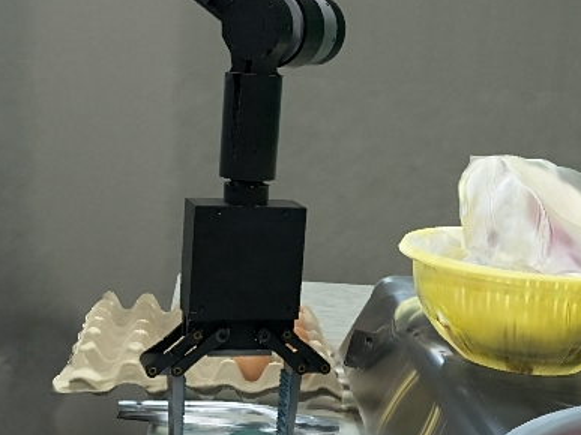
- Which one is more distant from the lens: the yellow basket at pixel (547, 305) or pixel (266, 365)?
- pixel (266, 365)
- Would you say pixel (562, 188) sits under 57 cm away from the camera?
- no
- Report the depth value at pixel (421, 323).
- ~104.9 cm
- how far away is pixel (421, 323) from pixel (491, 362)
- ~15.0 cm
- need distance the yellow basket at pixel (547, 305) to pixel (434, 398)
- ~11.8 cm
- How distant is pixel (428, 329) from pixel (562, 188)?
- ~18.0 cm
- How far back from the lens is pixel (428, 329)?
- ~102.8 cm
- Find out if pixel (431, 285) is farther than 55 cm from the camera
- yes
